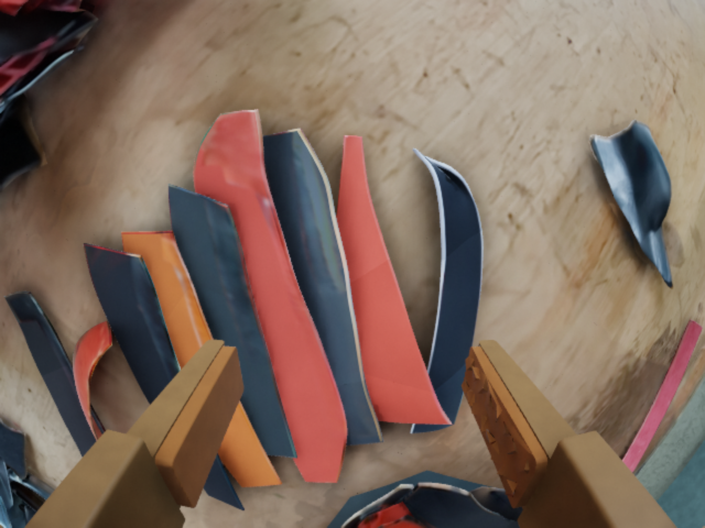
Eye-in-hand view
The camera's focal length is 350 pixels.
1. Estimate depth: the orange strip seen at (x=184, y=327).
145 mm
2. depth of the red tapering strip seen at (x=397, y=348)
146 mm
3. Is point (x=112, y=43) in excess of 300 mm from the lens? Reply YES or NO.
NO
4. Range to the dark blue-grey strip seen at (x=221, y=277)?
142 mm
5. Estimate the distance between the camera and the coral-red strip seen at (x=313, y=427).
160 mm
